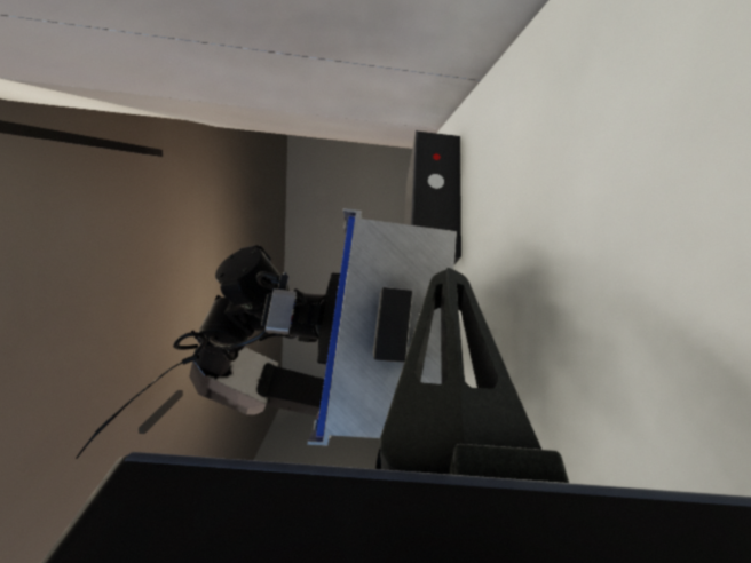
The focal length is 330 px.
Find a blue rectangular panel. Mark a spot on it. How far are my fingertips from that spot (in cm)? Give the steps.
Where the fingertips would meet: pixel (448, 282), depth ≈ 12.5 cm
Blue rectangular panel: pixel (340, 286), depth ≈ 19.0 cm
Ahead = object depth - fingertip depth = 19.0 - 12.5 = 6.5 cm
Right of the fingertips ≈ -5.6 cm
Down from the fingertips ≈ 0.9 cm
Total distance = sqrt(ahead^2 + right^2 + down^2) = sqrt(6.5^2 + (-5.6)^2 + 0.9^2) = 8.6 cm
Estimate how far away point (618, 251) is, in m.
0.16
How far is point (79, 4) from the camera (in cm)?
36.1
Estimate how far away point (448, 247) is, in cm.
20.4
